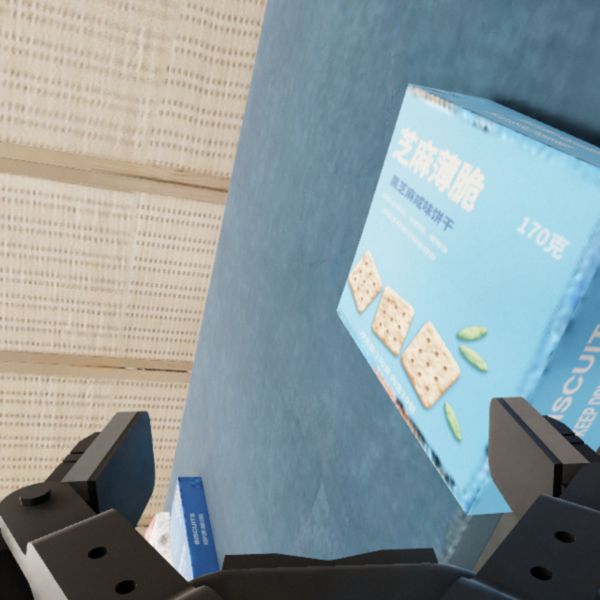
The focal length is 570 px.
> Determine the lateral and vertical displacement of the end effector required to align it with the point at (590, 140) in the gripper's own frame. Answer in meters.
0.120 meters to the right / 0.082 meters up
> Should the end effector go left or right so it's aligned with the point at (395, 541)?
right
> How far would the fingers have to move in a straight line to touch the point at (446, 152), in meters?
0.163 meters
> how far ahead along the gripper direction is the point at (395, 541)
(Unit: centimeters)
18.1 centimeters
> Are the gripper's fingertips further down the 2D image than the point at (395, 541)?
no
